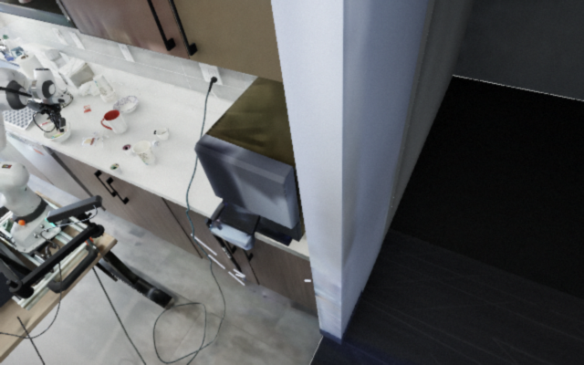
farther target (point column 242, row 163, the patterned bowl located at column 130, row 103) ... The patterned bowl located at column 130, row 103.
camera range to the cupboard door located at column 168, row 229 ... 7.1 ft.
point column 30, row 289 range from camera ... 3.8 ft.
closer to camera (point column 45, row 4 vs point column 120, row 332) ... Point column 45, row 4.
